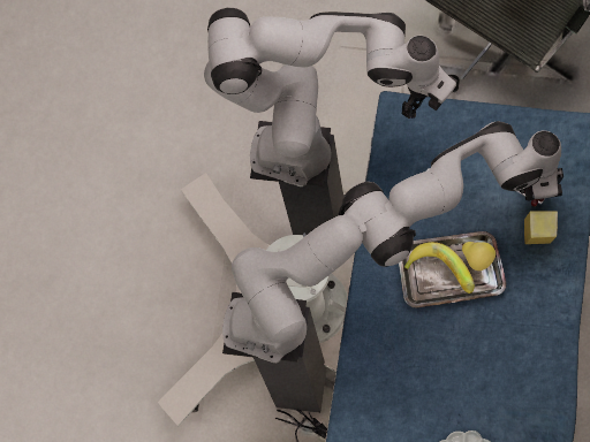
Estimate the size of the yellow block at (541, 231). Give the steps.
Real size ≈ 8.6 cm
Edges: (541, 211), (541, 243)
Size in pixels = 243 - 211 = 32 px
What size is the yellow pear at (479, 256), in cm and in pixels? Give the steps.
Real size ≈ 7.8 cm
Edges: (465, 256), (495, 256)
Size in pixels = 495 - 465 = 30 px
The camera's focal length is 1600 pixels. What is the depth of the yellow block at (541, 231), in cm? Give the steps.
Distance from the camera = focal length * real size / size in pixels = 1600 * 8.6 / 32 = 430.0 cm
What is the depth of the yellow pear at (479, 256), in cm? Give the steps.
Distance from the camera = focal length * real size / size in pixels = 1600 * 7.8 / 30 = 416.0 cm
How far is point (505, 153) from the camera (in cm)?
397.7
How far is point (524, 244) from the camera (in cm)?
428.7
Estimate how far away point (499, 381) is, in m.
4.175
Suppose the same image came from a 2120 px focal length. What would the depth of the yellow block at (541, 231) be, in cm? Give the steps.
Distance from the camera = focal length * real size / size in pixels = 2120 * 8.6 / 32 = 569.8 cm
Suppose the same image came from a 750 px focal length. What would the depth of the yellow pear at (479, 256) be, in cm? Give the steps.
Distance from the camera = focal length * real size / size in pixels = 750 * 7.8 / 30 = 195.0 cm
